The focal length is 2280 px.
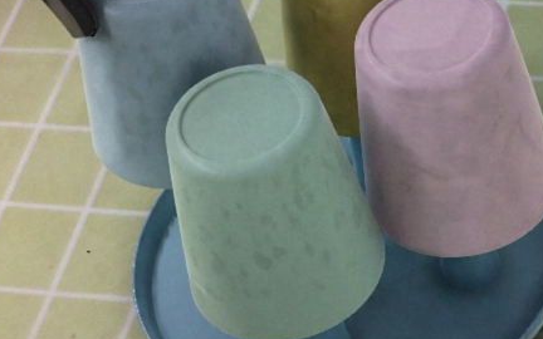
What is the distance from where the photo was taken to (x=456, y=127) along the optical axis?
2.668 feet

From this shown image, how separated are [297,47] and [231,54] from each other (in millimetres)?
47

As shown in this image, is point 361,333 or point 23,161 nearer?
point 361,333

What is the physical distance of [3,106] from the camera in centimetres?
104.6

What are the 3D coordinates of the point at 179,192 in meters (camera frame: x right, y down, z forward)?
(-0.033, 0.008, 0.817)

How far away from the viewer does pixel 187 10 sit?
83.1cm

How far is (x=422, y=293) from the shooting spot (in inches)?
36.01

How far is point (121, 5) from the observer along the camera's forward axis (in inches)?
32.66

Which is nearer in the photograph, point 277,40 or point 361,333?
point 361,333

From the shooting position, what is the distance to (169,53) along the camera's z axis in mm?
837

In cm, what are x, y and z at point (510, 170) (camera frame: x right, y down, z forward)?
(8.8, 0.0, 83.4)

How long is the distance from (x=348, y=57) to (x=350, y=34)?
1.1cm

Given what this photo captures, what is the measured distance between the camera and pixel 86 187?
999mm

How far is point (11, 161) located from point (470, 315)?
23.6 centimetres

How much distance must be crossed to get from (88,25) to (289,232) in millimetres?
106

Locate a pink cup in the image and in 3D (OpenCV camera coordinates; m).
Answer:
(450, 53), at (0.064, -0.042, 0.812)

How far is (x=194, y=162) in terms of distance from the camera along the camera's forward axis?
0.799 m

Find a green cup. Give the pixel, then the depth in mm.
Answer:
(282, 230), 808 mm
